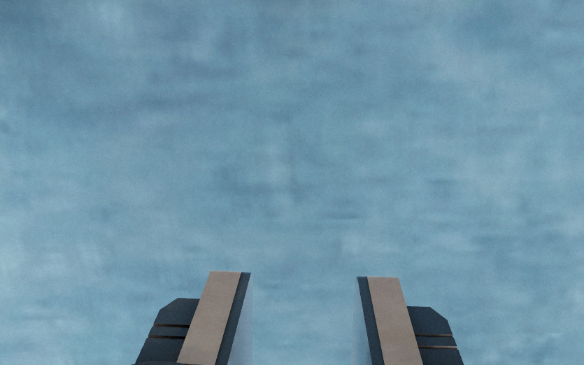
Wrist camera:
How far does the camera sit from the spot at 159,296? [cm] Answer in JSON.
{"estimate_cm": 26.0}
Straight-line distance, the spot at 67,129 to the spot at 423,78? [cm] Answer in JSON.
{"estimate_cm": 8.6}
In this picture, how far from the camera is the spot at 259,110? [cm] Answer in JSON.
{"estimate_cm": 22.8}
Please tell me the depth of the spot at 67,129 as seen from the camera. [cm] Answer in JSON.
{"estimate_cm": 23.3}
